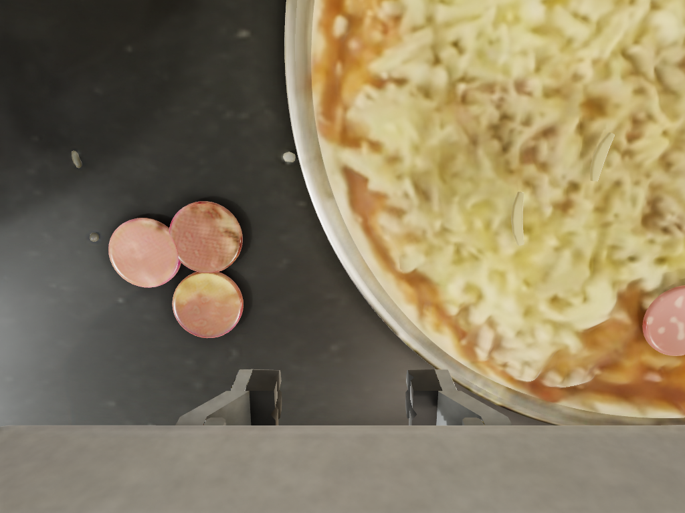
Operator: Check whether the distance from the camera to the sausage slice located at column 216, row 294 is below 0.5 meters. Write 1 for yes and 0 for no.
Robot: 1
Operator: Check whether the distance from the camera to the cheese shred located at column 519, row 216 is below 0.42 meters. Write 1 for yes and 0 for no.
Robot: 1
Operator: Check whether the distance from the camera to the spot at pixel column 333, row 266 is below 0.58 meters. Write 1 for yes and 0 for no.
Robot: 1
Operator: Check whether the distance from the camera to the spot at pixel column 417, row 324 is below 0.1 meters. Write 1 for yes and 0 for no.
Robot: 0
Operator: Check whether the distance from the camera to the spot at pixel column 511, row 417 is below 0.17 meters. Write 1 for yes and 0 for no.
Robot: 0
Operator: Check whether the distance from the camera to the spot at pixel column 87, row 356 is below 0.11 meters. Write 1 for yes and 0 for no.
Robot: 0
